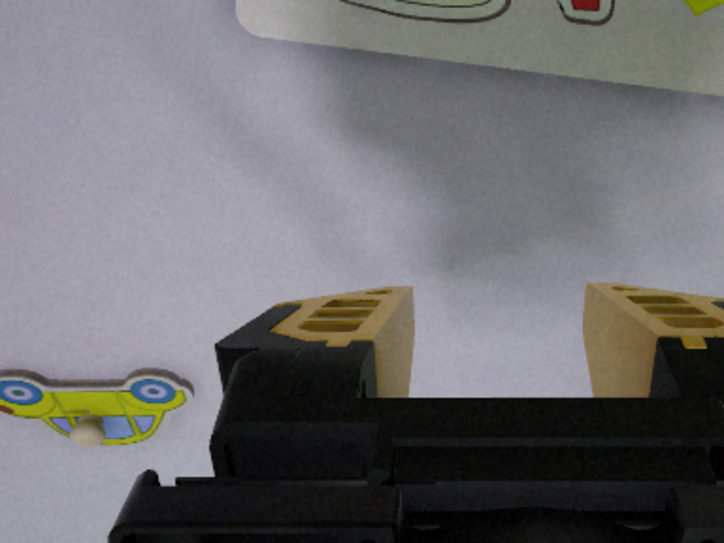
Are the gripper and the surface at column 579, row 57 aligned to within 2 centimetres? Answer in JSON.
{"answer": false}
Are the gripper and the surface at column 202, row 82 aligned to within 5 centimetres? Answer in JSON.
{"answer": false}
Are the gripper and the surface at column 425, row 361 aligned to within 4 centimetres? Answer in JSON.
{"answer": false}
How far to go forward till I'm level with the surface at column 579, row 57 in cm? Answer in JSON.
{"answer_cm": 4.3}
